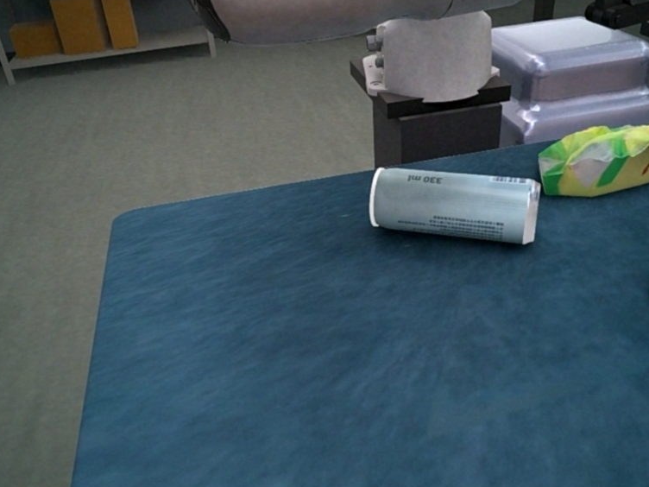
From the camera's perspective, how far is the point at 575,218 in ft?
1.850

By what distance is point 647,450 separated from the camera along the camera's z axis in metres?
0.353

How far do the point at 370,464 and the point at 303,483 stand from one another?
40 mm

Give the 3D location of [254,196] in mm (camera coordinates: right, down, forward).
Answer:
(-74, -49, 646)

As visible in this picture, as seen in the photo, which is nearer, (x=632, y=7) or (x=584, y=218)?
(x=632, y=7)

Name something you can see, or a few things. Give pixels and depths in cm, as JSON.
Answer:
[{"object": "light blue drink can", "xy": [475, 218], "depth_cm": 51.6}]

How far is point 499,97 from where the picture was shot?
0.818m

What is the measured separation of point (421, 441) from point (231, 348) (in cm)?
15.6

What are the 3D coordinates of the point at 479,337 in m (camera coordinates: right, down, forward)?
(0.111, 0.067, 0.442)

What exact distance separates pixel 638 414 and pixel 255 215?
1.233 ft

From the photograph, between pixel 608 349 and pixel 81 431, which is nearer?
pixel 81 431

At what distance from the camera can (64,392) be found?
4.844 ft

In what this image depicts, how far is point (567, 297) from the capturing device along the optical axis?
47.1 cm

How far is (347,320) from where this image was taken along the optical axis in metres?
0.467

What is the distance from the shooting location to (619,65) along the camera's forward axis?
2.929 feet

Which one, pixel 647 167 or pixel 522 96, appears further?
pixel 522 96

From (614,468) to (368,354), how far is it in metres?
0.165

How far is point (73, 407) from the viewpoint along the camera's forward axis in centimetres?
143.2
